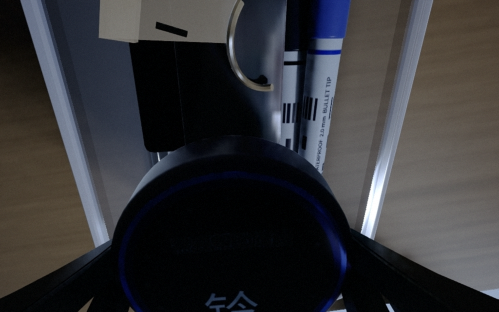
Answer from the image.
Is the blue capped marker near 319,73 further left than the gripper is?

Nope.

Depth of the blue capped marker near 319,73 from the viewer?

5 in.

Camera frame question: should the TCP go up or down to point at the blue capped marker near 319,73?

Up.

